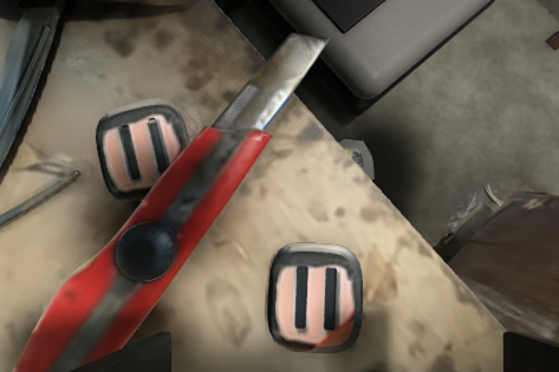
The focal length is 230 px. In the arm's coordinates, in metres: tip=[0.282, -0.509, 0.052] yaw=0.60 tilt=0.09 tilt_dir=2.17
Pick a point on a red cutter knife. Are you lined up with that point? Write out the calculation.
Red cutter knife: pixel (151, 233)
Going straight down, the gripper lands at: (318, 293)
Gap right in the image ≈ -0.064 m
Gap up in the image ≈ 0.028 m
Image right, in the arm's axes = (cos(yaw), sin(yaw)) = (cos(0.60), sin(0.60)) = (0.825, 0.565)
Image up, in the arm's axes = (-sin(yaw), cos(yaw)) = (-0.565, 0.825)
Move = gap right * image right + gap up * image up = -0.064 * (0.825, 0.565) + 0.028 * (-0.565, 0.825) = (-0.069, -0.013) m
Goal = tip + move = (0.282, -0.509) + (-0.069, -0.013) = (0.213, -0.522) m
Distance to move = sqrt((-0.069)^2 + (-0.013)^2) = 0.070 m
Lined up (within 0.02 m)? 0.070 >= 0.02, so no
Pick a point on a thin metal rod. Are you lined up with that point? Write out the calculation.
Thin metal rod: pixel (53, 188)
Going straight down, the gripper lands at: (318, 293)
Gap right in the image ≈ -0.119 m
Gap up in the image ≈ 0.045 m
Image right, in the arm's axes = (cos(yaw), sin(yaw)) = (cos(0.60), sin(0.60)) = (0.825, 0.565)
Image up, in the arm's axes = (-sin(yaw), cos(yaw)) = (-0.565, 0.825)
Move = gap right * image right + gap up * image up = -0.119 * (0.825, 0.565) + 0.045 * (-0.565, 0.825) = (-0.124, -0.030) m
Goal = tip + move = (0.282, -0.509) + (-0.124, -0.030) = (0.158, -0.539) m
Distance to move = sqrt((-0.124)^2 + (-0.030)^2) = 0.128 m
Lined up (within 0.02 m)? 0.128 >= 0.02, so no
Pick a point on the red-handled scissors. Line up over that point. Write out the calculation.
Red-handled scissors: pixel (33, 36)
Going straight down, the gripper lands at: (318, 293)
Gap right in the image ≈ -0.132 m
Gap up in the image ≈ 0.116 m
Image right, in the arm's axes = (cos(yaw), sin(yaw)) = (cos(0.60), sin(0.60)) = (0.825, 0.565)
Image up, in the arm's axes = (-sin(yaw), cos(yaw)) = (-0.565, 0.825)
Move = gap right * image right + gap up * image up = -0.132 * (0.825, 0.565) + 0.116 * (-0.565, 0.825) = (-0.174, 0.021) m
Goal = tip + move = (0.282, -0.509) + (-0.174, 0.021) = (0.108, -0.488) m
Distance to move = sqrt((-0.174)^2 + 0.021^2) = 0.175 m
Lined up to begin with (within 0.02 m)? 0.175 >= 0.02, so no
